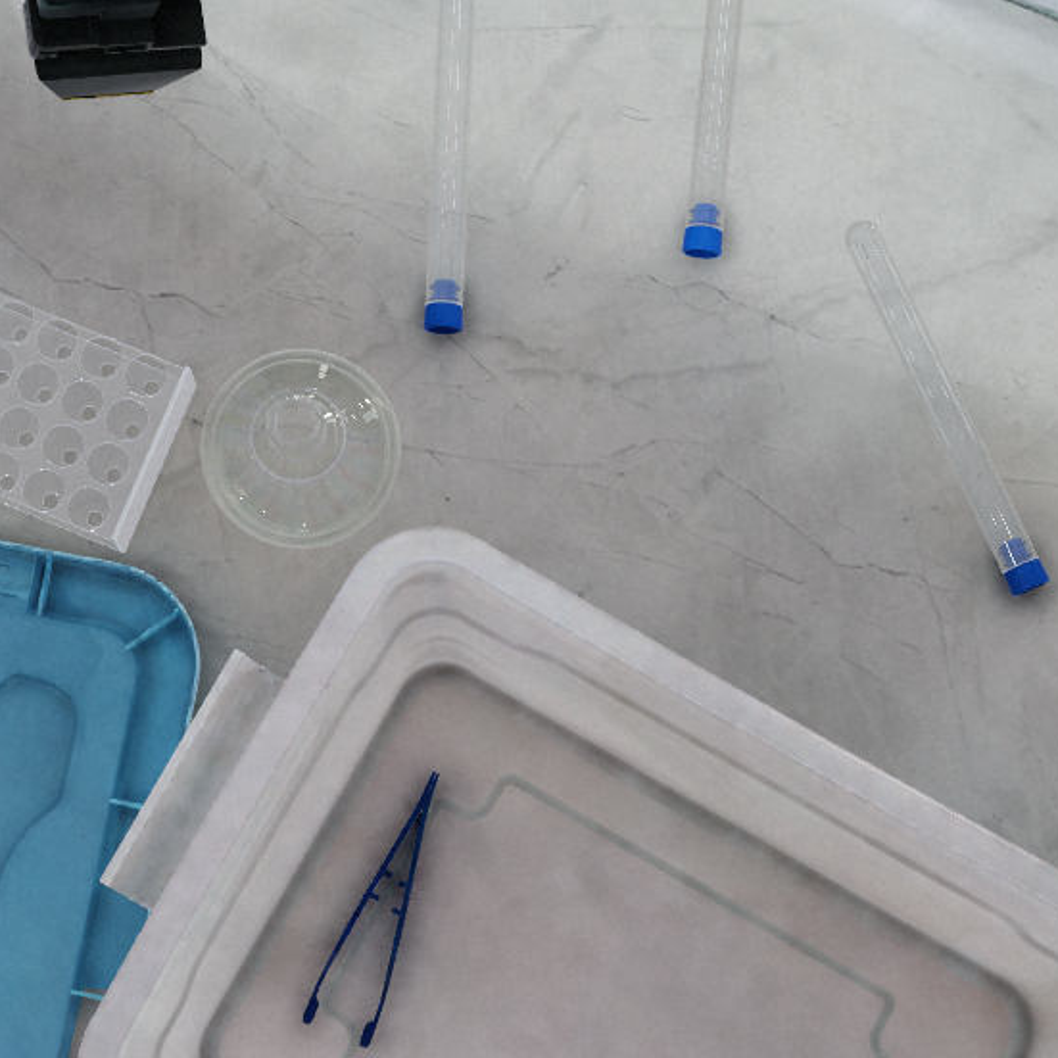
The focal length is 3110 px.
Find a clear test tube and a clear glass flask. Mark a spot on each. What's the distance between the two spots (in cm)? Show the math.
Clear test tube: at (978, 479), depth ≈ 122.4 cm
Clear glass flask: at (312, 450), depth ≈ 117.0 cm
Offset across the image ≈ 26.3 cm
Depth offset = 122.4 - 117.0 = 5.4 cm
Distance = sqrt(offset across the image^2 + depth offset^2) = sqrt(26.3^2 + 5.4^2) = 26.8 cm
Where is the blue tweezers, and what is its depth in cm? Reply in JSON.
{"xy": [429, 793], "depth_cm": 120.9}
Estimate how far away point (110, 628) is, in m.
1.236
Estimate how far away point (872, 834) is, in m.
1.084
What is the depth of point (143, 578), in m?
1.238
